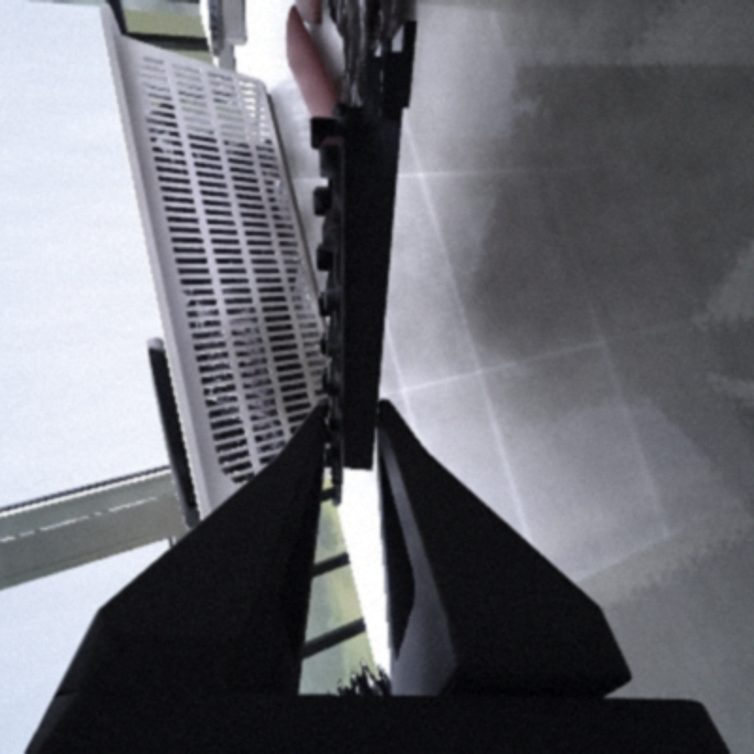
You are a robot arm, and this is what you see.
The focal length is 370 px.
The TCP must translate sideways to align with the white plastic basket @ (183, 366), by 13.2 cm left.
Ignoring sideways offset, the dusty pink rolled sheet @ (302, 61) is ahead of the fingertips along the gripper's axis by 23.1 cm.
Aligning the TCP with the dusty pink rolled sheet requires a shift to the left.
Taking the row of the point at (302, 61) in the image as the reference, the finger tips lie below it.
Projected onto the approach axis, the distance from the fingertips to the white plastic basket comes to 14.2 cm.
